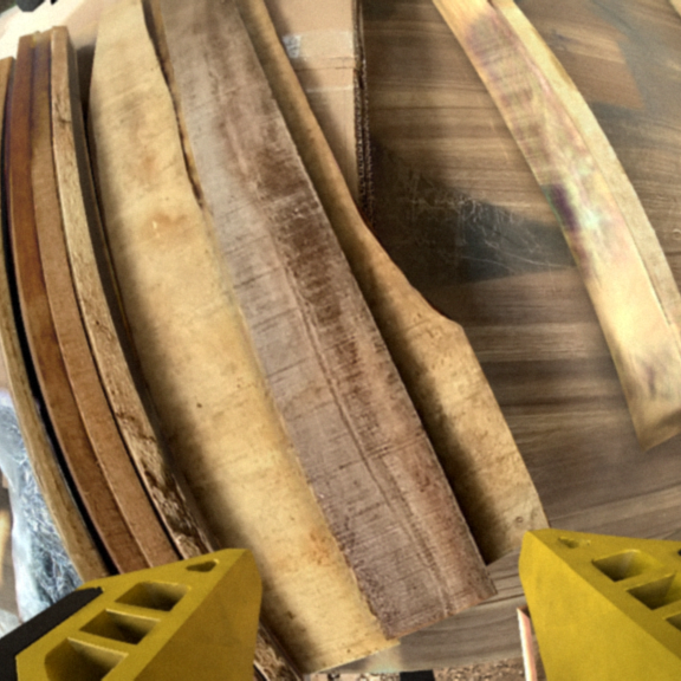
Prompt: how much distance between gripper fingers and the wide greyish-brown board at 370,520
Give it in cm. A rough figure will do. Format: JSON
Response: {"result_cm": 14}

Prompt: Should the hand be moved left or right to match up with the bark-edged wood strip at 156,454? Format: JSON
Response: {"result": "left"}

Prompt: Relative to the gripper, where exactly is the long wood strip at 610,274: left/right, above/below, ahead/behind? Give it in cm. A rough figure will do. Format: JSON Count right and up and forward as positive.
Response: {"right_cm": 21, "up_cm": 3, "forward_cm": 27}

Prompt: Left of the end effector or right of it, where's the point at 672,467? Format: JSON
Response: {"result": "right"}

